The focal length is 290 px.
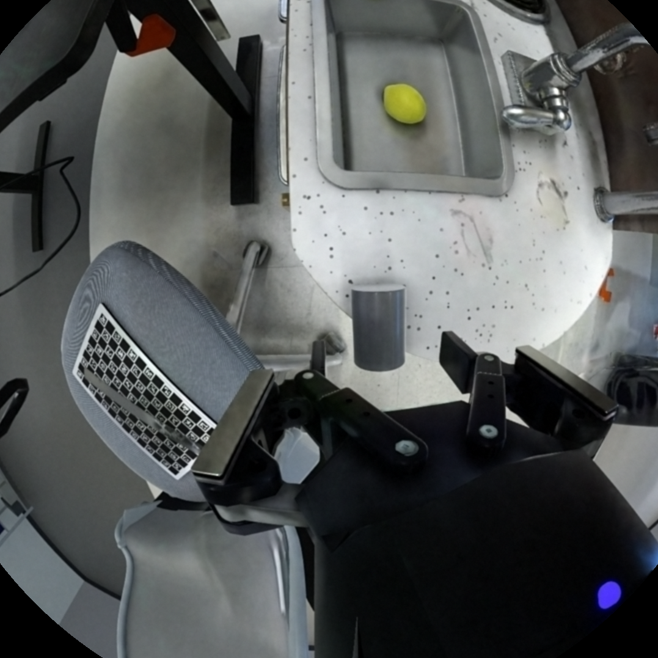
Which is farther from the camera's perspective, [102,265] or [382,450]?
[102,265]

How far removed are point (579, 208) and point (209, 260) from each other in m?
0.86

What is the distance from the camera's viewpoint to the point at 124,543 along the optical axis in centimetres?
37.3

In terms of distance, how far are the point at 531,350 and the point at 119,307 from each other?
0.49 m

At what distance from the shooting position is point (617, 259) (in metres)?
0.75

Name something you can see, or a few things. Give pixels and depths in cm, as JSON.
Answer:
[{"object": "grey cylinder", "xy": [379, 302], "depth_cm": 20.0}, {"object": "yellow lemon", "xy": [405, 104], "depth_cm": 21.4}, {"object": "sink", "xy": [353, 152], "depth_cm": 26.2}, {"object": "tap lever", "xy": [519, 112], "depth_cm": 15.7}, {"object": "calibration board", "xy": [134, 378], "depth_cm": 39.2}]

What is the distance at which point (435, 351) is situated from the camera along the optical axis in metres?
0.26

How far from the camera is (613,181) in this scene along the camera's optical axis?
19.0 centimetres

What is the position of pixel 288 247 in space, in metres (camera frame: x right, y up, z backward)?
(-0.114, 0.228, -0.778)

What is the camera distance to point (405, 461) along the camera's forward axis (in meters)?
0.07

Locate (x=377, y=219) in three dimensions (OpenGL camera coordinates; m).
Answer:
(0.041, 0.090, -0.223)

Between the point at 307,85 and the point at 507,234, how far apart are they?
0.23 metres

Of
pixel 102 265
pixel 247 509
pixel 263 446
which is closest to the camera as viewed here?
pixel 247 509

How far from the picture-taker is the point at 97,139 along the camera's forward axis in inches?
25.48

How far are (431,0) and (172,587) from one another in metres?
0.96

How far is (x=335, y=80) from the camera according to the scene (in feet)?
0.68

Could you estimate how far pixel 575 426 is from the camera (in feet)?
0.22

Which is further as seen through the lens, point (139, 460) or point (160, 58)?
point (160, 58)
